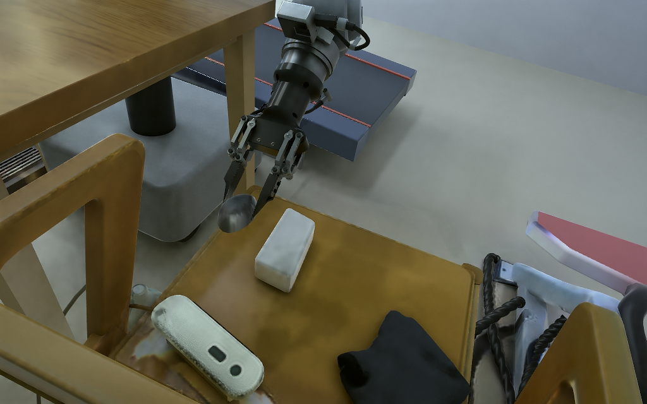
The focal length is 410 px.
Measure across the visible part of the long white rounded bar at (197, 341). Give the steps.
Actual span: about 6.5 cm
Edges: (182, 357), (217, 321)
Span in the image = sqrt((217 - 182)^2 + (357 - 321)^2) = 50 px
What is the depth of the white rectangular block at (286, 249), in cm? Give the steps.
Actual span: about 6.9 cm
Edges: (267, 239), (304, 258)
Span in the image = sqrt((304 - 267)^2 + (258 - 239)^2) = 42 px
Distance from the camera = focal length * actual span / span in the image = 410 * 6.9 / 42 = 67.4 cm
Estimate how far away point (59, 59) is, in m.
0.455
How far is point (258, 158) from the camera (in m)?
1.445
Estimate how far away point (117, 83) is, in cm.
47.5
